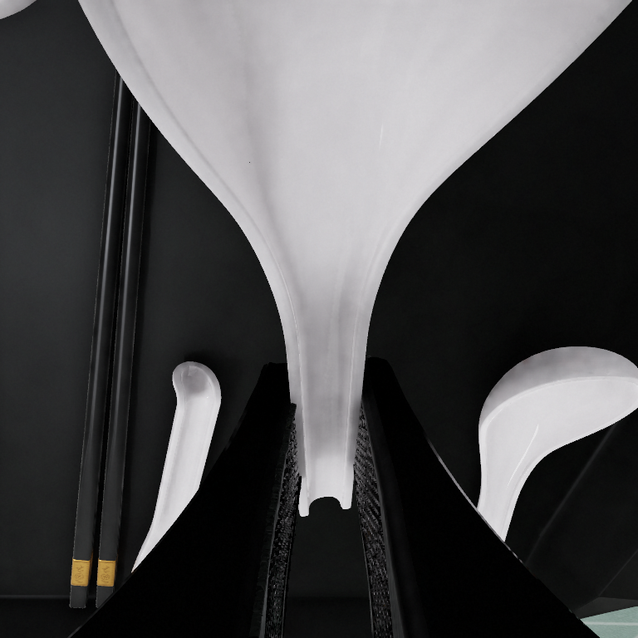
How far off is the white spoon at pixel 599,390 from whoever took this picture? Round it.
16 cm

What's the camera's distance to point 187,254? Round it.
14 cm

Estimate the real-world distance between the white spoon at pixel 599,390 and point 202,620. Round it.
14 cm

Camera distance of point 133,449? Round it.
18 cm

